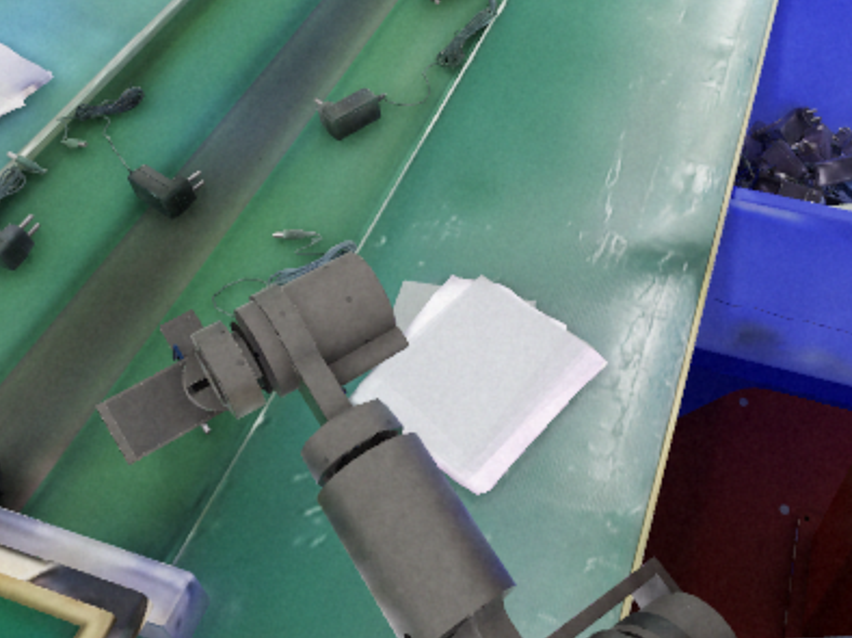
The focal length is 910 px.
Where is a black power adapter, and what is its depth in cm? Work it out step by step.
Pixel: (331, 120)
Edges: (320, 120), (380, 108)
Size in the image = √((380 - 320)² + (120 - 108)²) = 61 px
Actual size ≈ 6.8 cm
Depth = focal length · actual size / size in the image = 910 · 6.8 / 61 = 101.4 cm
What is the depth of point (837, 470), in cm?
115.6
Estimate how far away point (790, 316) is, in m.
1.185
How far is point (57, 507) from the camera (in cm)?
73.9
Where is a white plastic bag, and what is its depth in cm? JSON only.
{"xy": [487, 342], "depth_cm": 80.0}
